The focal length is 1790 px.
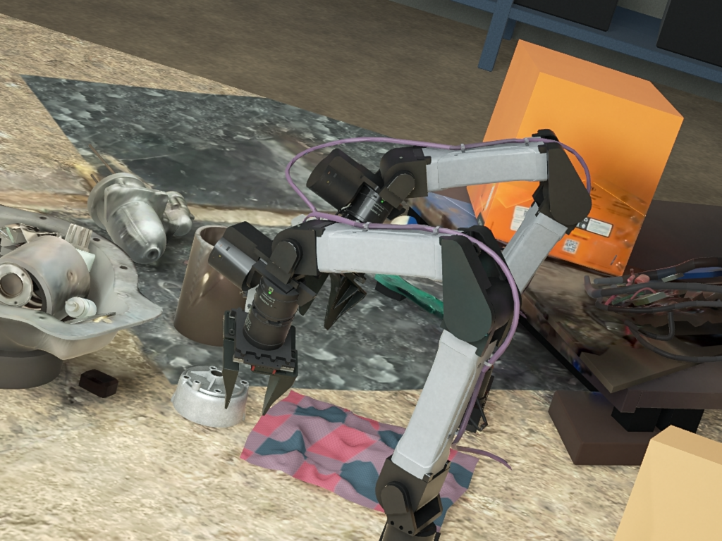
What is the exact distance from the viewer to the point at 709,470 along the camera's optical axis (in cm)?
231.6

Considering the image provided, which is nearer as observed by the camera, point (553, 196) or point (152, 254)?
point (553, 196)

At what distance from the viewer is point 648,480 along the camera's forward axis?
233.8 cm

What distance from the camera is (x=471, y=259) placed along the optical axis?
2.105 meters

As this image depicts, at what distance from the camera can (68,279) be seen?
245.5cm

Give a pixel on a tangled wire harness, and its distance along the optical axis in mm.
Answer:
(704, 287), 2909 mm

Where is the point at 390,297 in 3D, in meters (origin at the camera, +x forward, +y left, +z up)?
(3.118, -0.051, -0.047)

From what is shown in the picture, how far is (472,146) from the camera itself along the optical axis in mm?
2637

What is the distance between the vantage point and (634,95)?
3085 mm

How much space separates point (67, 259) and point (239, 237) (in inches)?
12.49

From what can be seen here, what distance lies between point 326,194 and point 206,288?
251 mm

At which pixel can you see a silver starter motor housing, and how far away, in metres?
[149,221], 2.946 metres

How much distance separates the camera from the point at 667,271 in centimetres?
310.2

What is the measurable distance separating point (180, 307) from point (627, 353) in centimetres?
70.7

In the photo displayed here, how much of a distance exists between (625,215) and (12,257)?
1.135 m

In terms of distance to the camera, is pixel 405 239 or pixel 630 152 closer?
pixel 405 239

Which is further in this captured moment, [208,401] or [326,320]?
[326,320]

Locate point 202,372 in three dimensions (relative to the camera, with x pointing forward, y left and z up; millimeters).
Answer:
(2538, 226, -145)

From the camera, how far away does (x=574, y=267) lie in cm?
312.4
